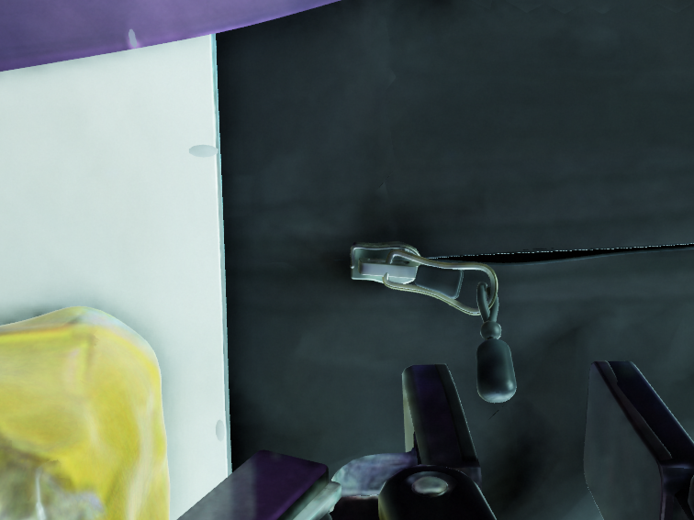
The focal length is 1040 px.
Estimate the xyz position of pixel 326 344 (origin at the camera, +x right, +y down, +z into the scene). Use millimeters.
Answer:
(-4, 17, 214)

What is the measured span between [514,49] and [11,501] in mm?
123

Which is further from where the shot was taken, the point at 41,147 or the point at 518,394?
the point at 518,394

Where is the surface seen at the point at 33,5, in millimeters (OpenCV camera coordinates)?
(-54, -44, 176)

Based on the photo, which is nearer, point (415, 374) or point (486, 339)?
point (415, 374)

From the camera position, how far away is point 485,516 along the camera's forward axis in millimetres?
116

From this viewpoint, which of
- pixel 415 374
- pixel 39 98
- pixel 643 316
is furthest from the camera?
pixel 643 316

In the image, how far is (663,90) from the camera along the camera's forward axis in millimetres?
201

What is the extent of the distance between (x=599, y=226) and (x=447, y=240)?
3.0cm

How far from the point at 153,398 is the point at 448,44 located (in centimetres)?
8.9

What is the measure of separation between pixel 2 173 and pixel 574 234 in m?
0.110

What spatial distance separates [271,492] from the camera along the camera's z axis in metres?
0.115

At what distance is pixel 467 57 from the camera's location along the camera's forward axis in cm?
20.4

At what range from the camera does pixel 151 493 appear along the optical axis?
7.53 inches

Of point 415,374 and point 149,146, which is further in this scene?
point 149,146

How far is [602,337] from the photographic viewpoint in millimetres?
213

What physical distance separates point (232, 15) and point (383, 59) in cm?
3.5

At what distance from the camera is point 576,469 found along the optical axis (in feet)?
0.698

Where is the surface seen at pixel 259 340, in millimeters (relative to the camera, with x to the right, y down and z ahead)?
(-18, 17, 214)

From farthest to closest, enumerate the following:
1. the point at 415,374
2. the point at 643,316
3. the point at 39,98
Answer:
the point at 643,316 → the point at 39,98 → the point at 415,374

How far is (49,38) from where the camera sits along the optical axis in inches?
7.17

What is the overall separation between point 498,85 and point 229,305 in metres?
0.070

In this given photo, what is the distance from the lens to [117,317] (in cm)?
20.2
